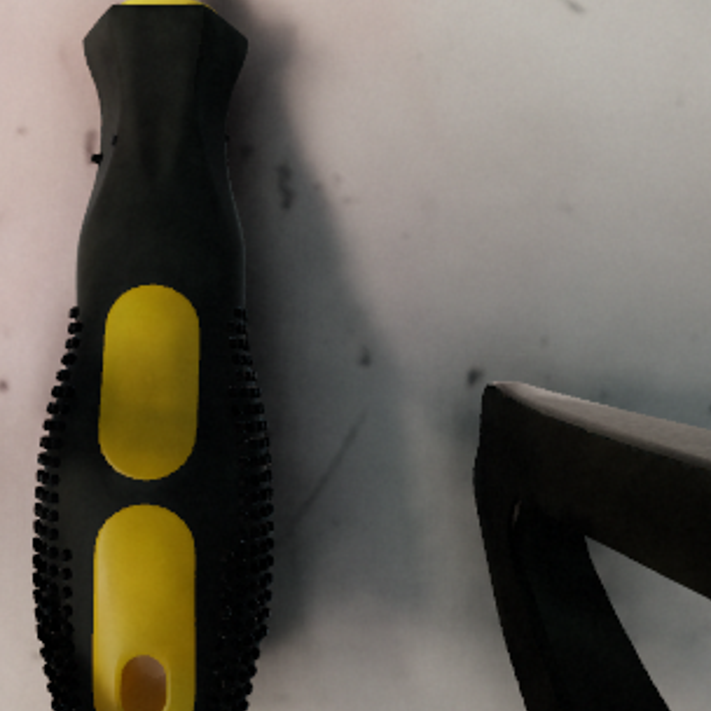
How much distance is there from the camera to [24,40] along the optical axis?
0.09 meters

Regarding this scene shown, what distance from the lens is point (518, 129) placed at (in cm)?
10.2

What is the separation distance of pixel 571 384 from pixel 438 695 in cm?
4.3

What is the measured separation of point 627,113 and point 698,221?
0.02 metres

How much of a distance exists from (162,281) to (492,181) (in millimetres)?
49

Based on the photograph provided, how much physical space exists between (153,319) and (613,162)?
66 millimetres

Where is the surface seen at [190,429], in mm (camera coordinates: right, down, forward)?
(-17, 7, 73)

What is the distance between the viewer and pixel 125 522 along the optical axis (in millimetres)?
70

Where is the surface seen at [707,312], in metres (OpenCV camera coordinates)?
(0.045, -0.006, 0.106)

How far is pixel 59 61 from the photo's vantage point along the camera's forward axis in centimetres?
9.1

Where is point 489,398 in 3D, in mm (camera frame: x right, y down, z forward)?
(13, 4, 82)

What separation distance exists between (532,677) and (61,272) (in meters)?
0.07

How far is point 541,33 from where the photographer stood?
10.2 cm

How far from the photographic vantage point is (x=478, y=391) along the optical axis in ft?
0.33

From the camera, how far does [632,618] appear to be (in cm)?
10.6

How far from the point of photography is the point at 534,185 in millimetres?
102

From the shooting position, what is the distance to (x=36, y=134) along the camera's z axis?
0.09 meters
